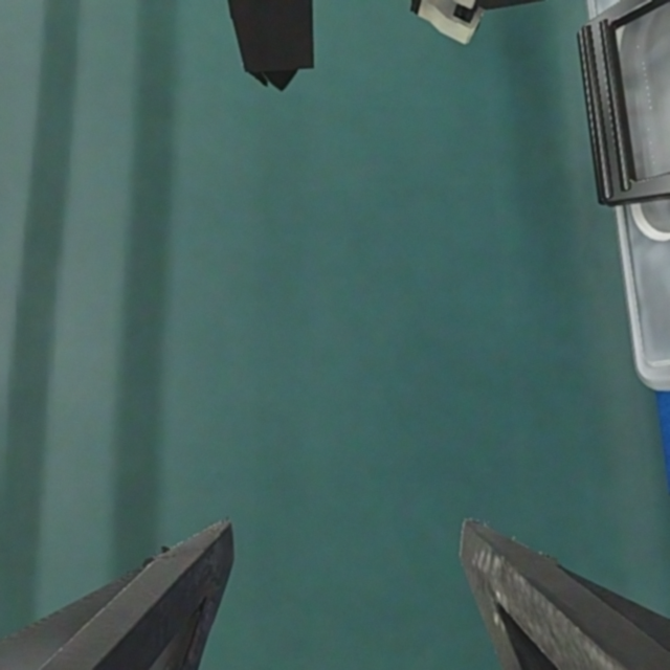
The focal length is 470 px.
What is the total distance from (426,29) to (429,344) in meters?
0.391

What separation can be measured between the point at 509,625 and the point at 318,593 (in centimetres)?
40.6

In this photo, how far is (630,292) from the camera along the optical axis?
28.2 centimetres

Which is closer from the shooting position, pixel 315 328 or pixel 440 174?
pixel 315 328

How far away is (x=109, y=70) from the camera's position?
1.809ft

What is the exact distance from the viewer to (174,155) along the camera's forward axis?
53.7 centimetres

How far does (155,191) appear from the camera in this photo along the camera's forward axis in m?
0.529

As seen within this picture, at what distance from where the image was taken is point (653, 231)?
0.262 meters

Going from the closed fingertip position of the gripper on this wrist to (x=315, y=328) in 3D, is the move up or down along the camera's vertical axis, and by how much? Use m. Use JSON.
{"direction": "up", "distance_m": 0.065}

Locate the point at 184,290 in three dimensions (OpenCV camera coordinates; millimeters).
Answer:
(-164, -49, 509)

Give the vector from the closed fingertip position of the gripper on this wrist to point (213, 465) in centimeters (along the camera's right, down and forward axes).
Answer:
(-12.9, 7.6, 34.2)

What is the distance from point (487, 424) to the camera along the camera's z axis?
0.493m

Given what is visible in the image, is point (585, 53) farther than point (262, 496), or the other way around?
point (262, 496)

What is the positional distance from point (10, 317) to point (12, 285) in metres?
0.036

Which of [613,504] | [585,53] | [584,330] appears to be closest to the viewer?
[585,53]

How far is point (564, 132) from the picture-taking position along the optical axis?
540mm

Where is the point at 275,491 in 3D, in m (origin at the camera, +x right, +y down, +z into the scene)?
(-0.060, 0.160, 0.477)

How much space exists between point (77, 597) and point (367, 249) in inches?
18.14

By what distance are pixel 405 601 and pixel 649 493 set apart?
0.853ft

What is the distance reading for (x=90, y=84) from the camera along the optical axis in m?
0.548

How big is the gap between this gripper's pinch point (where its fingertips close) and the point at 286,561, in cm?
37.4

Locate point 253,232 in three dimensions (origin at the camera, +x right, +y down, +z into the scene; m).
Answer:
(-0.091, -0.115, 0.524)

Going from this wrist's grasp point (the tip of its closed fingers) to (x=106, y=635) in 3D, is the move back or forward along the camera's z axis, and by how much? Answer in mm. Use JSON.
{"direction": "back", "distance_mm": 61}

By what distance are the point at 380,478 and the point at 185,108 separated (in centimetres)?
47.5

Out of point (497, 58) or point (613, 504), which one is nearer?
point (613, 504)

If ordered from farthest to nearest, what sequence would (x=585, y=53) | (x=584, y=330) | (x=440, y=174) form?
(x=440, y=174)
(x=584, y=330)
(x=585, y=53)

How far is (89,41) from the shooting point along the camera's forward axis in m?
0.556
